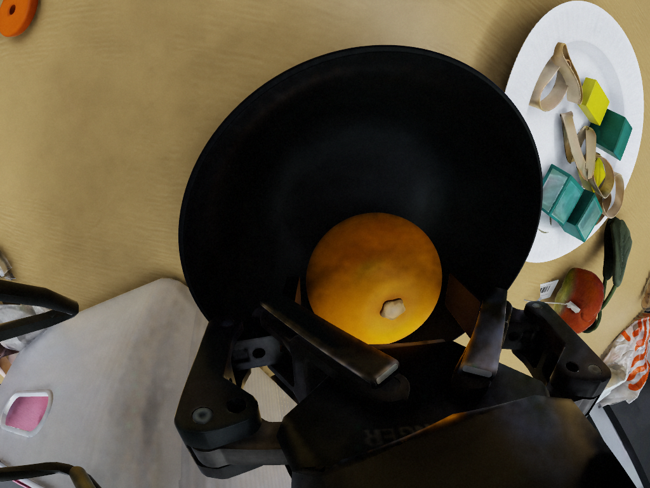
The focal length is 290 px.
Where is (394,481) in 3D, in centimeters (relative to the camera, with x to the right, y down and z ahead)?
(1.0, 3.4, 3.0)

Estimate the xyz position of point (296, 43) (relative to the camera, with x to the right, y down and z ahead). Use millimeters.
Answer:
(-15, -101, 121)

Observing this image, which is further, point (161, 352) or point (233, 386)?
point (161, 352)

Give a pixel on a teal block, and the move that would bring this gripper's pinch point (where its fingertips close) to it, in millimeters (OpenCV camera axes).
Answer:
[607, 132], offset (204, -115, -26)

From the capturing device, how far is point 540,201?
11.2 cm

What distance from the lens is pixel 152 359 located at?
12.6 cm

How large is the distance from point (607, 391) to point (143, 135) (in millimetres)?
1231

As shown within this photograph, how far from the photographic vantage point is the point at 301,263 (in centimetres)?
18.6

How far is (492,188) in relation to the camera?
14.1cm

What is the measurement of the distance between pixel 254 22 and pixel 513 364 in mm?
534

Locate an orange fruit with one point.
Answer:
(348, 266)

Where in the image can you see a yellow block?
(595, 108)

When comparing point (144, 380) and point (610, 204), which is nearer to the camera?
point (144, 380)

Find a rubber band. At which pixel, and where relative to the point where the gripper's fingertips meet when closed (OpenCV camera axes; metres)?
[574, 90], offset (0.143, -0.129, -0.044)

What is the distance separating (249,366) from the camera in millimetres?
108

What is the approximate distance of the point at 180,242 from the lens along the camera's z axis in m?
0.098

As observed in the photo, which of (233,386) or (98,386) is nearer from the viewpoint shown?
(233,386)

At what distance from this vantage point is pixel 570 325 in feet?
0.767

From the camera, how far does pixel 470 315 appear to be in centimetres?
12.8

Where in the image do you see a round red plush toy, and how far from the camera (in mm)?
[583, 305], 219 mm

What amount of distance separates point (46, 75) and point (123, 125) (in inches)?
2.86

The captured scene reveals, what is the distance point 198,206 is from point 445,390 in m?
0.105
